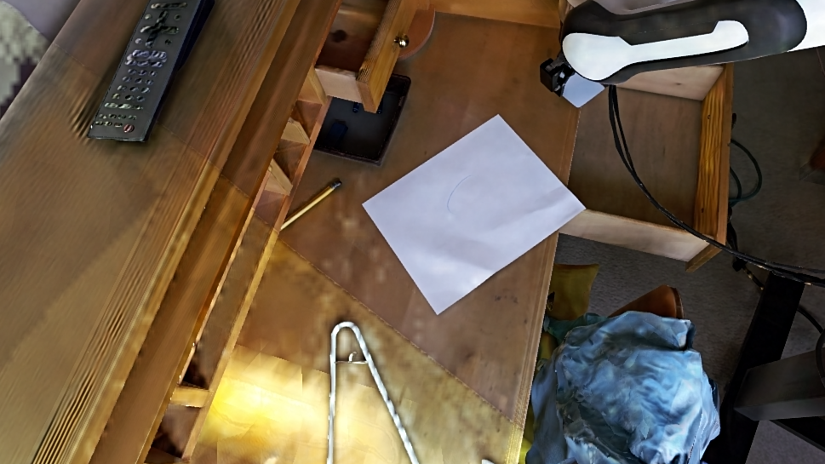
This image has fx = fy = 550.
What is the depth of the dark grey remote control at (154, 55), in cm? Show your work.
Actual span ≈ 5.7 cm
Endpoints: (128, 43), (181, 68)
Span in pixels = sqrt((181 - 128)^2 + (68 - 43)^2) = 59 px
Distance = focal length * actual span / span in pixels = 550 * 5.7 / 59 = 53.1 cm
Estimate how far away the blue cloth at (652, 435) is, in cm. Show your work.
Actual span ≈ 26.9 cm
Endpoints: (533, 439), (719, 434)
Span in pixels = sqrt((719 - 533)^2 + (439 - 434)^2) = 186 px
Distance = focal length * actual span / span in pixels = 550 * 26.9 / 186 = 79.5 cm
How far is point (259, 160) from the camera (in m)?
0.55
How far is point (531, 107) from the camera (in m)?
0.94
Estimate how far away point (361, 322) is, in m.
0.82
